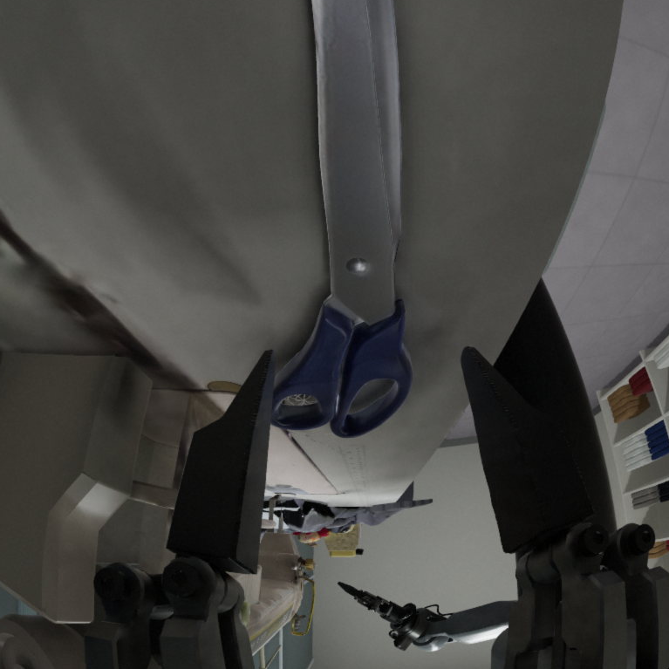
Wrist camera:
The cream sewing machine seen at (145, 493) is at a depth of five inches.
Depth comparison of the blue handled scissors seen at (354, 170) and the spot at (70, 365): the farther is the spot at (70, 365).
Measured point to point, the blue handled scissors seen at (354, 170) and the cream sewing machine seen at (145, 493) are six inches apart.
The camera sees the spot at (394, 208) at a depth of three inches.
